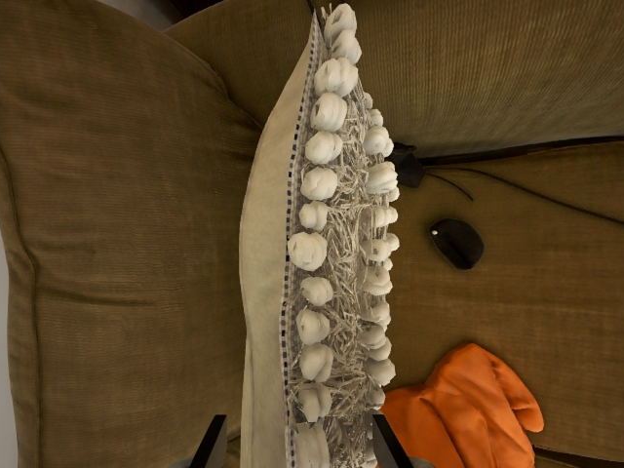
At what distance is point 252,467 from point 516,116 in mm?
512

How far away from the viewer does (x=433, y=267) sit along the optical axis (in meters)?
0.491

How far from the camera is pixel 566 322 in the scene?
0.433 m

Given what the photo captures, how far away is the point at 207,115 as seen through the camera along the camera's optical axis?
312mm

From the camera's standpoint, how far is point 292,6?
11.89 inches

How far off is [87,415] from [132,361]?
0.074 m

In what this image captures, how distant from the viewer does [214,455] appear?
0.107 m

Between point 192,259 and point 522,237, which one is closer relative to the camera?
point 192,259

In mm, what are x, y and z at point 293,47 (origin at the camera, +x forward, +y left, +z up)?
(312, 29, 260)

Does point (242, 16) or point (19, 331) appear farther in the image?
point (242, 16)

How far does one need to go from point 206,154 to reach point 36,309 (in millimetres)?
283

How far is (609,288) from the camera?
16.25 inches

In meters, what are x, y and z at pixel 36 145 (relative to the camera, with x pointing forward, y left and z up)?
(0.229, 0.319, 0.101)

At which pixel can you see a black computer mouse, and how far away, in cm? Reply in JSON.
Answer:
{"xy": [466, 244], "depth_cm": 44.0}

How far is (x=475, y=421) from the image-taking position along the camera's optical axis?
425 millimetres

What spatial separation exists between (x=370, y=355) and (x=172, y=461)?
14.90 inches

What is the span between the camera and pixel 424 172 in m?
0.491

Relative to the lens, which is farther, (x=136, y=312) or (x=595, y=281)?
(x=595, y=281)

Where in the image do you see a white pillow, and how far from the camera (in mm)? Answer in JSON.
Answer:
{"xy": [299, 185], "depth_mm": 124}
